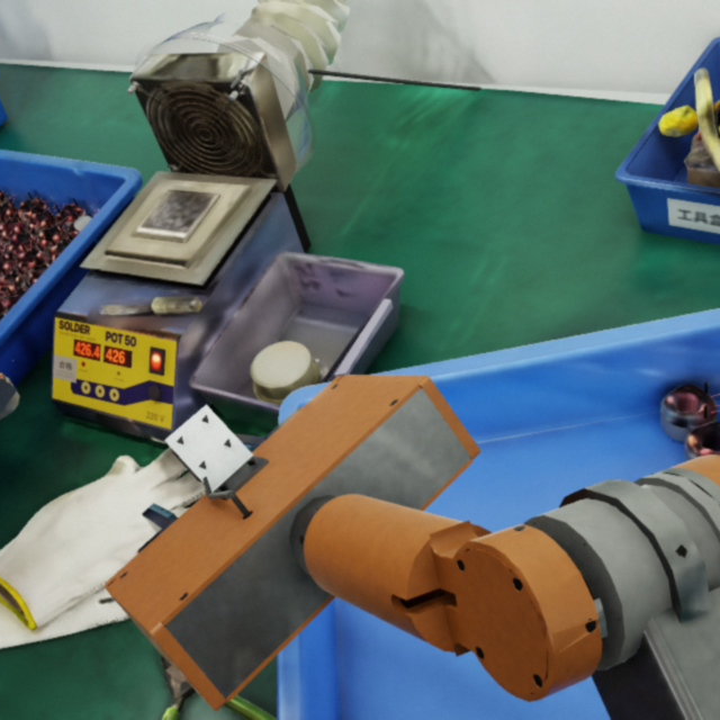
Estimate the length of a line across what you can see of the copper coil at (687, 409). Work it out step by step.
Physical span ≈ 3.9 cm
Endpoints: (661, 426), (710, 395)
Span in pixels = √((710 − 661)² + (426 − 395)²) = 58 px
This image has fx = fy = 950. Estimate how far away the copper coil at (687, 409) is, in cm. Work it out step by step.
Distance from the camera = focal length × physical span ÷ span in pixels = 950 × 3.9 ÷ 58 = 63.9 cm
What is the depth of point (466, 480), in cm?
69.4
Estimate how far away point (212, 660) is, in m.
0.373
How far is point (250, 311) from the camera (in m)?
0.829
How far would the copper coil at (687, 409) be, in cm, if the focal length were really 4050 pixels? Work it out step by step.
Distance from the camera = focal length × physical span ÷ span in pixels = 4050 × 3.9 ÷ 58 = 272.3 cm
